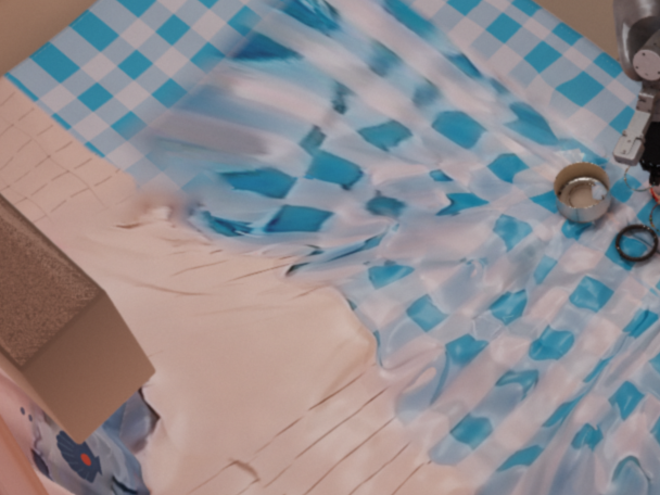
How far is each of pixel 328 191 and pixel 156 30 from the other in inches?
21.18

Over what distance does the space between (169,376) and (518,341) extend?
638mm

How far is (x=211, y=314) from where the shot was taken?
365.5 cm

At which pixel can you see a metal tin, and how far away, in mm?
(570, 173), 3647 mm

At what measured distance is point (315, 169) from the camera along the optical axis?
3.785 m

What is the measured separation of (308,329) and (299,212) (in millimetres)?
274

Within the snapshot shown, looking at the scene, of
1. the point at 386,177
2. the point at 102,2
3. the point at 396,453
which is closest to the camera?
the point at 396,453

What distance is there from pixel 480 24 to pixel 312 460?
935 mm

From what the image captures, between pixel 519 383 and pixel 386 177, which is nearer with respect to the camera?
pixel 519 383

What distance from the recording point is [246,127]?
3851 mm

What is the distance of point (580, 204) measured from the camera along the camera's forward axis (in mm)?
3634

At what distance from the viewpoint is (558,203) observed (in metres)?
3.613

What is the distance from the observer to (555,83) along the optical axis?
3.749 m

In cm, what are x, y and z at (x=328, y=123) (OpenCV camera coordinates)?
(-0.3, -23.9, 381.9)

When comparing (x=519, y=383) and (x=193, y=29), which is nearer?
(x=519, y=383)

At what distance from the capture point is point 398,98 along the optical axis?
381.5 centimetres

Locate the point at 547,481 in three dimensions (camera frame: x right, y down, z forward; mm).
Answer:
(373, 401, 3404)

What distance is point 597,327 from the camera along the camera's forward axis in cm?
354.8
